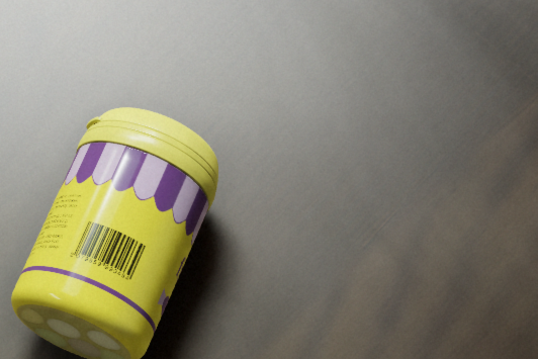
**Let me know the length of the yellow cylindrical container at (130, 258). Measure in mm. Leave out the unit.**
101

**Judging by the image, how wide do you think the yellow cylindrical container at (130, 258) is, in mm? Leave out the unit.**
57

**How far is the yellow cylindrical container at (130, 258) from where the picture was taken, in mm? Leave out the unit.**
662

